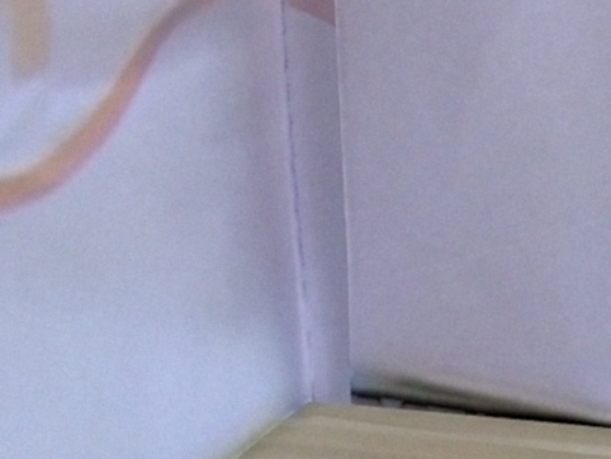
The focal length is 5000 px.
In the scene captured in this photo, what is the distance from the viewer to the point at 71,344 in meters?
1.399

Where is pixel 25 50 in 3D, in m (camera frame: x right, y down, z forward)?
(-0.077, -0.050, 1.385)

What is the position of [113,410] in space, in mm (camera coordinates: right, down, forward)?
(-54, 51, 1412)

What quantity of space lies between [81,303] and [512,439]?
15.4 centimetres

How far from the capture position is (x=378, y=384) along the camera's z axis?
1.536m

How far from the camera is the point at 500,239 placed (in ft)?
4.940

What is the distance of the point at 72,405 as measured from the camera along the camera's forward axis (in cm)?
139.1

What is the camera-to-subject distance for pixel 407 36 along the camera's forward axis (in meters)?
1.496

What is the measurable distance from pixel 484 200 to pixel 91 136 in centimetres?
14.3

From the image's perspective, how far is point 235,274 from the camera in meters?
1.488

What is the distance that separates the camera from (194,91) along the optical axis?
1468mm

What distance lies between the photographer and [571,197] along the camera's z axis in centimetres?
149.9

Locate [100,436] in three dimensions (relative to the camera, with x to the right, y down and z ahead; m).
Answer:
(-0.057, 0.058, 1.401)

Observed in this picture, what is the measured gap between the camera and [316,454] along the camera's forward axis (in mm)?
1479
